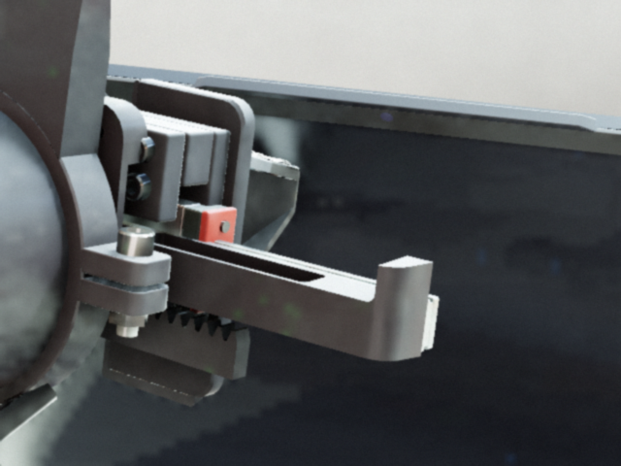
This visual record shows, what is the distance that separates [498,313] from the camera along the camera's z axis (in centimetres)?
44.0

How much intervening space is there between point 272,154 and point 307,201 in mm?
18

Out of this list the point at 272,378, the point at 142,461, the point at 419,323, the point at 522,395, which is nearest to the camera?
the point at 419,323

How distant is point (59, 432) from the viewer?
0.571 m

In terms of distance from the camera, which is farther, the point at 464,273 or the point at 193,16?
the point at 193,16

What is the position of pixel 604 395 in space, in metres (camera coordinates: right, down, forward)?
(0.078, 0.043, 0.456)

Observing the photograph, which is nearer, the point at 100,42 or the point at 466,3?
the point at 100,42

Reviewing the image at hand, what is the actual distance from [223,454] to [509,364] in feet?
0.416

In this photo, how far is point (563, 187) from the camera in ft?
1.287

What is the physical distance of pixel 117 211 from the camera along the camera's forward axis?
31.7cm

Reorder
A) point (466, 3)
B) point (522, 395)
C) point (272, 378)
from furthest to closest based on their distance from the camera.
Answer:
point (466, 3), point (272, 378), point (522, 395)

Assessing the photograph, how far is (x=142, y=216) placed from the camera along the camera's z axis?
32.3 centimetres

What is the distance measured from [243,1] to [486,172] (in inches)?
25.18

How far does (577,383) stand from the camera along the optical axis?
455 mm

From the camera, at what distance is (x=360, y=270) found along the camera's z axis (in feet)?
1.454

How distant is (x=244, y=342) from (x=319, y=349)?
0.537 ft

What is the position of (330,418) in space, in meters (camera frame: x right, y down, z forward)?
(0.006, 0.055, 0.510)

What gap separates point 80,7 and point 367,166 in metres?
0.121

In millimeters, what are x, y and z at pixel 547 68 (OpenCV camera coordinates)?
(135, -93, 981)

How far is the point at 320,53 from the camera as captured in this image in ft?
3.336

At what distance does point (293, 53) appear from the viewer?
3.352 ft

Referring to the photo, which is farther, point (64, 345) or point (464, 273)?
point (464, 273)

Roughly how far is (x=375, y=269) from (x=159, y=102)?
114mm
